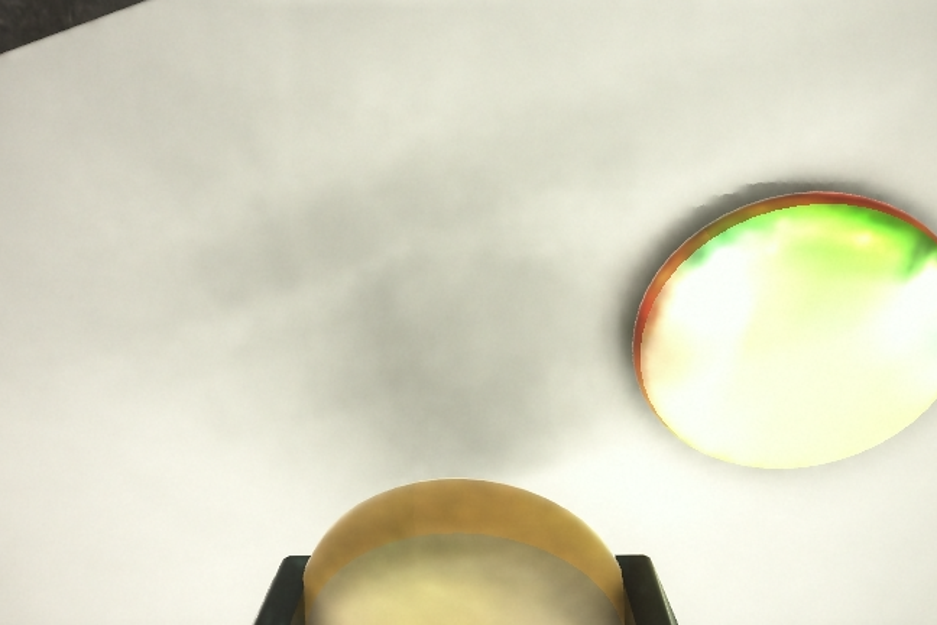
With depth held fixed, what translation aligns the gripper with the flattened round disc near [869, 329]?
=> Shift it 8.7 centimetres right and 4.8 centimetres up.
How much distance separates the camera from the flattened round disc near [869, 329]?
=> Looks like 16.2 centimetres.
